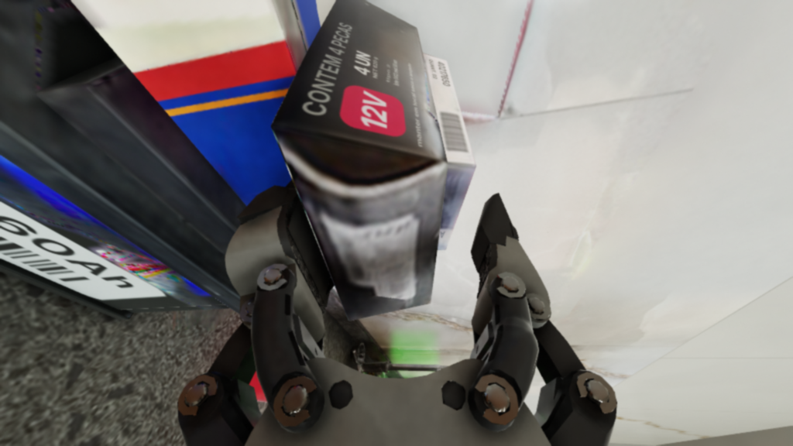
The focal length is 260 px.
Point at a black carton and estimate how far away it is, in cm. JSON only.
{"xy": [354, 182], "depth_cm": 8.2}
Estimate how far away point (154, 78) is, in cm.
8.8
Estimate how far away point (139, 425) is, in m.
0.24
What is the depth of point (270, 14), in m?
0.07
